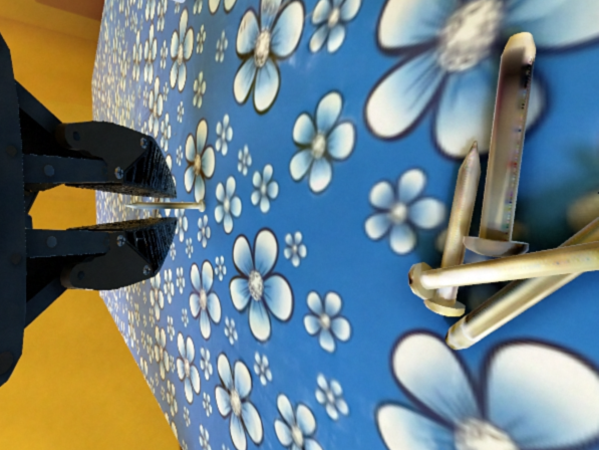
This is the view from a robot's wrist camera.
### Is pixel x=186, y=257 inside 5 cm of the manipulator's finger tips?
no

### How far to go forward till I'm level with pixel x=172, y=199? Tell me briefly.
8.3 cm along the approach axis.

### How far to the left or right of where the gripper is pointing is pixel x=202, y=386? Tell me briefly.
That's 0.9 cm right.

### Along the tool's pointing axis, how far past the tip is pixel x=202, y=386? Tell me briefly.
It's 3.0 cm.

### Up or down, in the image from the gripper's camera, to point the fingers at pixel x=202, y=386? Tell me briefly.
Nudge it down.

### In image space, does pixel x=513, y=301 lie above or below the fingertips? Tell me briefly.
In the image, pixel x=513, y=301 is below the fingertips.

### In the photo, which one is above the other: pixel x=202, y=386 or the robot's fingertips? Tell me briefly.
In the photo, the robot's fingertips are above pixel x=202, y=386.

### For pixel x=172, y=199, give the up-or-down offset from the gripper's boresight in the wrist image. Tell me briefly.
0.8 cm up in the wrist view.

